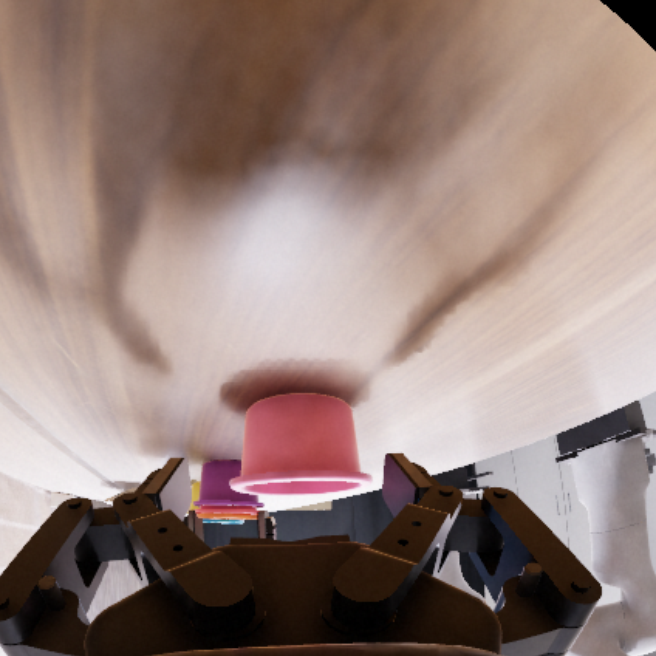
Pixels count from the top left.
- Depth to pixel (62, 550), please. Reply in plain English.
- The camera is separated from pixel (62, 550) by 5.4 cm.
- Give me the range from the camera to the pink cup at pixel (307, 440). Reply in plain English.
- In this image, the depth of the pink cup at pixel (307, 440) is roughly 14.5 cm.
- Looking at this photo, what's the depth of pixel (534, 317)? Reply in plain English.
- From the lens, pixel (534, 317) is about 11.8 cm away.
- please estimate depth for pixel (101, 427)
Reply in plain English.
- From where the picture was taken, pixel (101, 427) is about 19.4 cm away.
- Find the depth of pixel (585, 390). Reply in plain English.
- Judging by eye, pixel (585, 390) is 19.3 cm from the camera.
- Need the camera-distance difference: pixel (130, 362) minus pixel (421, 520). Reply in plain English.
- Measured from the camera, pixel (130, 362) sits behind pixel (421, 520) by 5.2 cm.
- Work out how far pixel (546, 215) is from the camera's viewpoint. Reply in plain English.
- From where the picture was taken, pixel (546, 215) is about 7.7 cm away.
